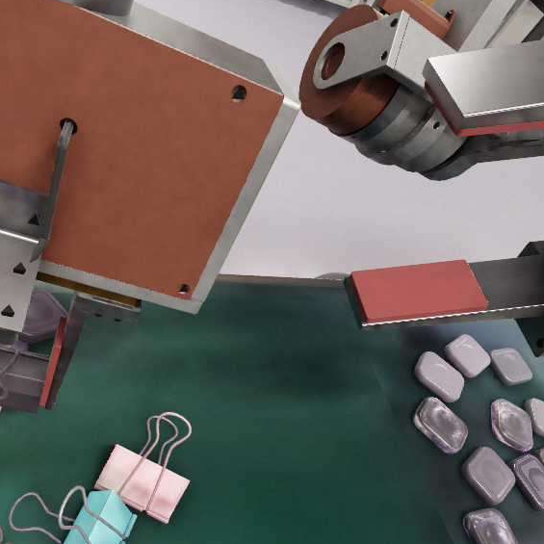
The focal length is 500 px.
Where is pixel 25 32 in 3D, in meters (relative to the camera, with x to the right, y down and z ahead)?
(-0.066, -0.060, 0.135)

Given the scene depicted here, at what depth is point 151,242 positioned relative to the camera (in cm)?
17.5

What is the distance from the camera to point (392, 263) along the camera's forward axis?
2098 millimetres

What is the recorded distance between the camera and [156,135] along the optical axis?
156 mm

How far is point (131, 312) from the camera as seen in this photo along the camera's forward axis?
19.2cm

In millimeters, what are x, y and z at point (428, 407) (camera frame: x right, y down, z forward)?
(136, 129, 462)

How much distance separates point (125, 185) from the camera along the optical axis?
0.162 m

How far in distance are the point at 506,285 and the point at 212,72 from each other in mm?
127

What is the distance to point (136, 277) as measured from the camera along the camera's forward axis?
0.181m

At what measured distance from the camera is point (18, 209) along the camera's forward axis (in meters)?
0.156

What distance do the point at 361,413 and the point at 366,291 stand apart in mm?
277

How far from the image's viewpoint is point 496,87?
129 millimetres

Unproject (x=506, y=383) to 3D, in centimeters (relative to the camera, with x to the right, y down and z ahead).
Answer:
(23.6, 12.6, 55.3)

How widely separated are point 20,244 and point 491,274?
168 millimetres

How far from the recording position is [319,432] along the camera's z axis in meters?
0.396
